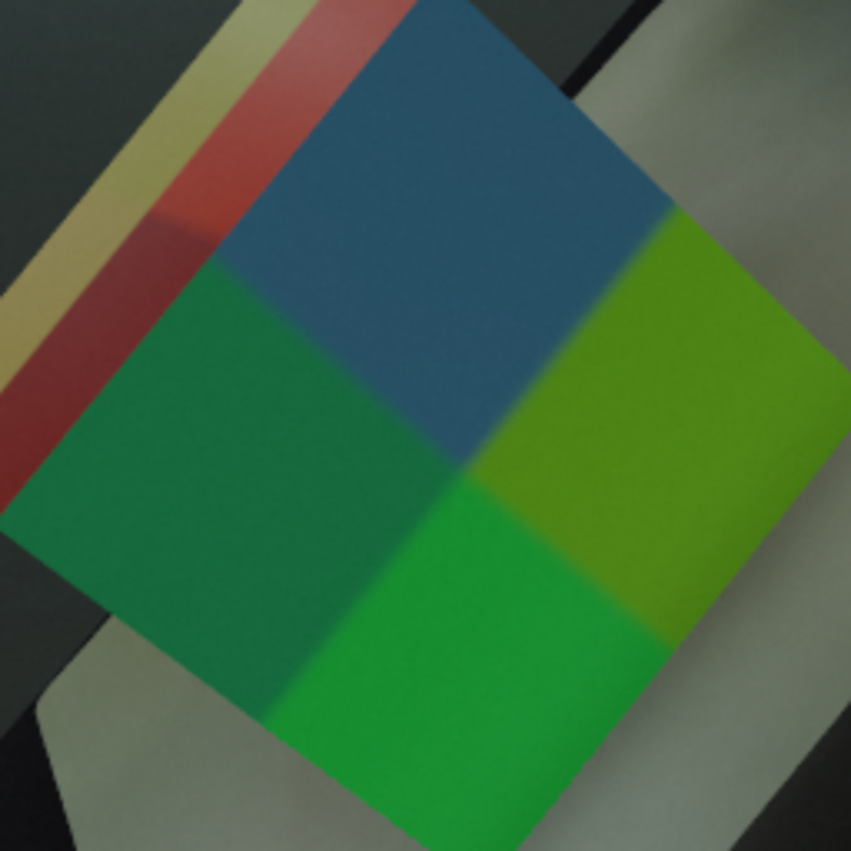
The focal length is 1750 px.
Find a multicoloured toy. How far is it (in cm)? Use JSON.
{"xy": [486, 367], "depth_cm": 12.6}
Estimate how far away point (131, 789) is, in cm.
19.3
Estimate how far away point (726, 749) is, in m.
0.123
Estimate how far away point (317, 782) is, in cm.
16.4
